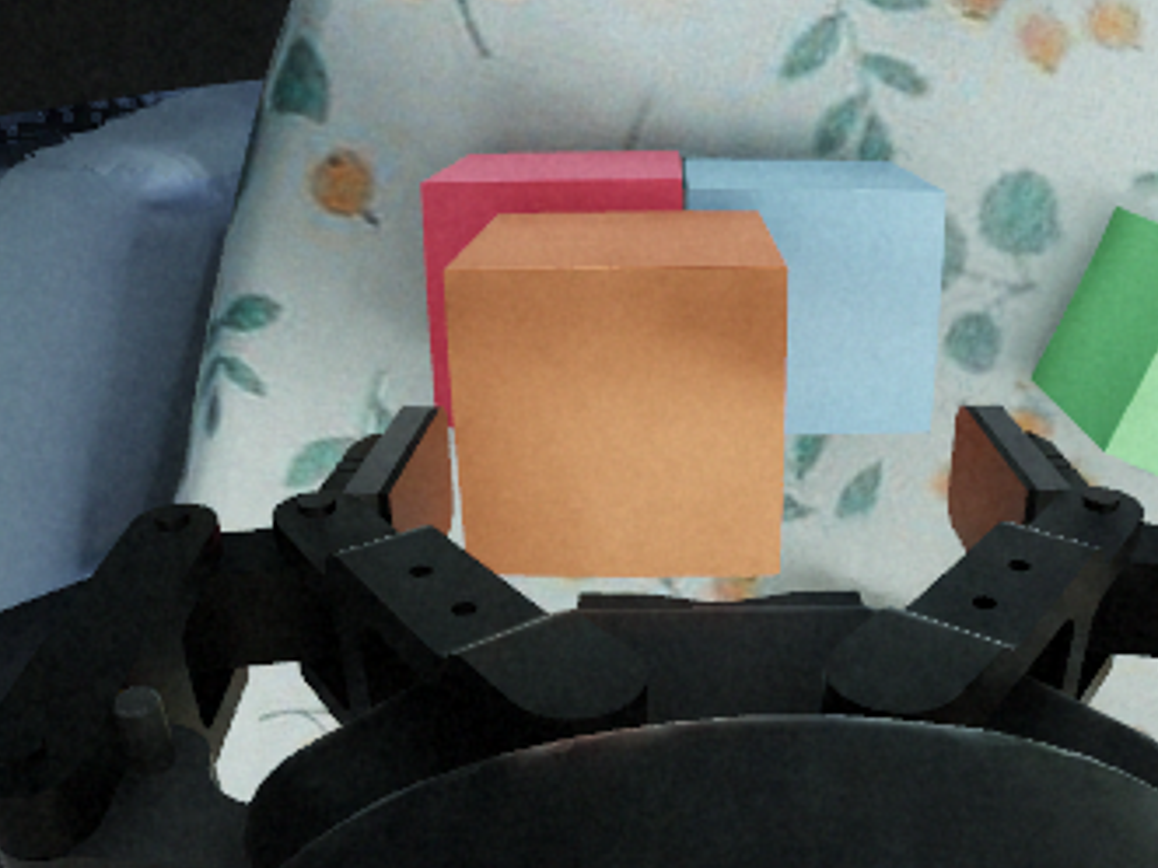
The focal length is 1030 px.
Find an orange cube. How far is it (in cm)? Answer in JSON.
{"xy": [676, 463], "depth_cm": 21.5}
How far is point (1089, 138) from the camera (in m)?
0.337
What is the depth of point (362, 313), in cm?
35.1
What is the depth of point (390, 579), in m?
0.098
